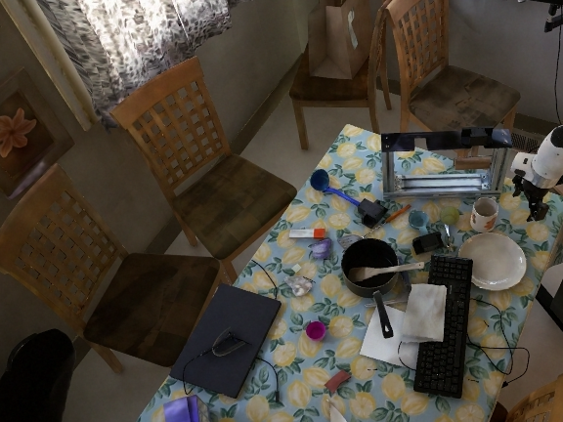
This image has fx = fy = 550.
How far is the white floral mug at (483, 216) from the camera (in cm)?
184.9
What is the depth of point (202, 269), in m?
2.26
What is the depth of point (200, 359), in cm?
169.6
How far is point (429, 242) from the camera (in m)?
1.85
